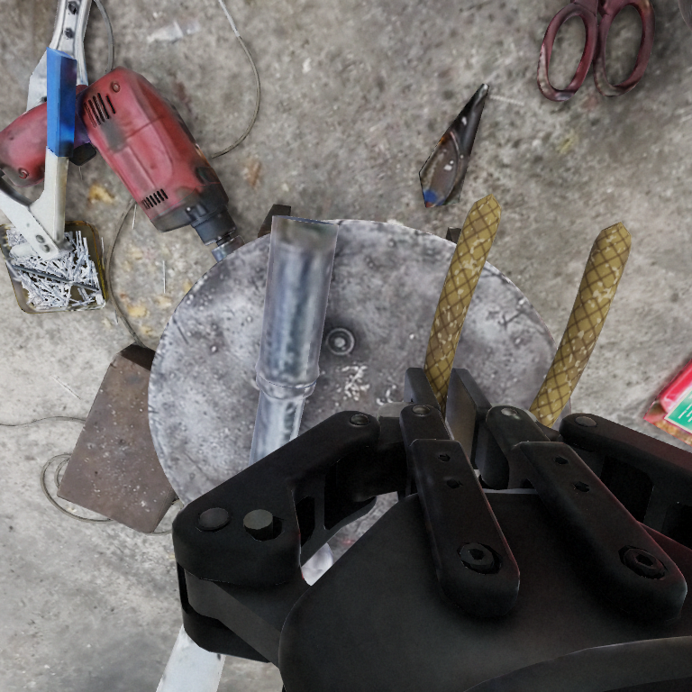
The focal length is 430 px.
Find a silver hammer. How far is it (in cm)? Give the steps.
Location: (288, 266)
Edge pixels: (260, 340), (320, 347)
Size in the image = √((320 − 260)² + (347 − 340)²) = 60 px
Physical size ≈ 2.8 cm
Depth = focal length × physical size / size in the image = 430 × 2.8 / 60 = 20.1 cm
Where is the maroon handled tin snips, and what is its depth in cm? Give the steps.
Location: (607, 13)
Edge pixels: (540, 50), (651, 50)
Size in the image = 651 − 540 = 111 px
Physical size ≈ 9.5 cm
Depth = focal length × physical size / size in the image = 430 × 9.5 / 111 = 36.8 cm
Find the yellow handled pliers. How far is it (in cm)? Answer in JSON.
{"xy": [573, 347], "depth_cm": 14.9}
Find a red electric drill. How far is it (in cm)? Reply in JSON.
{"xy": [144, 121], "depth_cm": 37.9}
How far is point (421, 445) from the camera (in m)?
0.096
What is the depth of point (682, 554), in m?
0.075
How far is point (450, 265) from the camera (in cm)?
14.5
